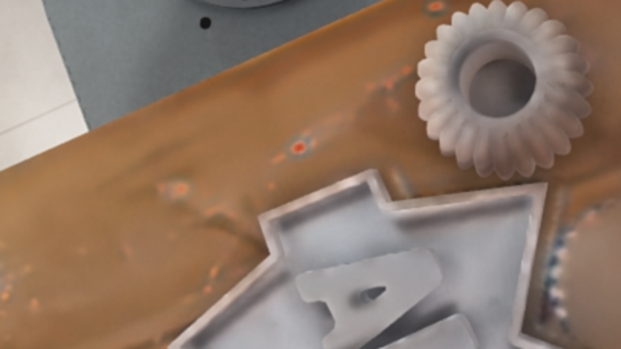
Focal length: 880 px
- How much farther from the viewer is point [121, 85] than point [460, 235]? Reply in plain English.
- Point [121, 85] sits deeper in the scene than point [460, 235], by 61.5 centimeters.
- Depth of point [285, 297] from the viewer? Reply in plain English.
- Along the camera's viewing axis, point [285, 297] is 29.8 centimeters out.
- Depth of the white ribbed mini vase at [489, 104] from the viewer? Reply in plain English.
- From where the picture was taken, the white ribbed mini vase at [489, 104] is about 27.7 centimeters away.
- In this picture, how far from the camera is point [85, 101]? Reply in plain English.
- Relative to the camera, point [85, 101] sits at a depth of 90.8 centimeters.
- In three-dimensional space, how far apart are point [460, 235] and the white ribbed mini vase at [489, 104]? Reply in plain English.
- From point [460, 235] to the white ribbed mini vase at [489, 104] it is 4.3 centimeters.
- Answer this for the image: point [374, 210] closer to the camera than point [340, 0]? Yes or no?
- yes
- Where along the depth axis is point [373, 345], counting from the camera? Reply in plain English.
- Measured from the camera, point [373, 345] is 29.0 centimeters away.
